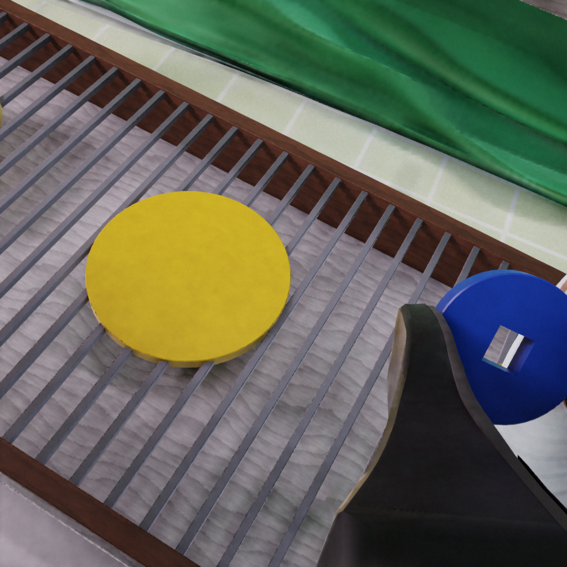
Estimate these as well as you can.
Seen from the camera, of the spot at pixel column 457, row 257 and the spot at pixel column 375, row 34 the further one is the spot at pixel column 375, row 34.
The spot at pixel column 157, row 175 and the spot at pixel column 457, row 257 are 0.131 m apart.
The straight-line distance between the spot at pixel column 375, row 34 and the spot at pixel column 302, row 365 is 0.217 m.
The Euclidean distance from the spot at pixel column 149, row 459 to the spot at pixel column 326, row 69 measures 0.264 m.
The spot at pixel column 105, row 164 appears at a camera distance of 0.303 m.
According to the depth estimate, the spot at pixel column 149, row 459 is 0.231 m from the camera.
